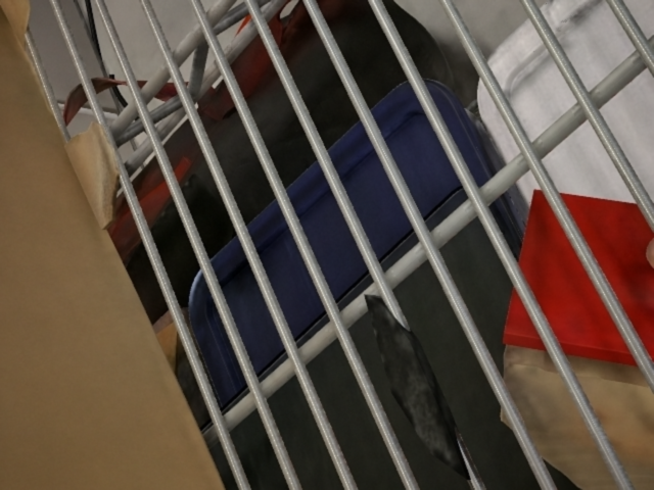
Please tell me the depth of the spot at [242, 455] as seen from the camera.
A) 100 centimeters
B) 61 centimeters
A

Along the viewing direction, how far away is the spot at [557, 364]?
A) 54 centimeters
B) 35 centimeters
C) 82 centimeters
B

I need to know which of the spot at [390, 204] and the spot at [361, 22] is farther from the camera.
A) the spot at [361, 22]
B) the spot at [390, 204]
A

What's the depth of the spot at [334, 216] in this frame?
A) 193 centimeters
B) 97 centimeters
B

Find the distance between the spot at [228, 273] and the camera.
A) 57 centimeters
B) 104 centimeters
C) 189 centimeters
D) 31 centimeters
B

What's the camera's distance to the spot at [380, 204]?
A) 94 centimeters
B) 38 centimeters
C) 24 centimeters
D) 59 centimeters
A

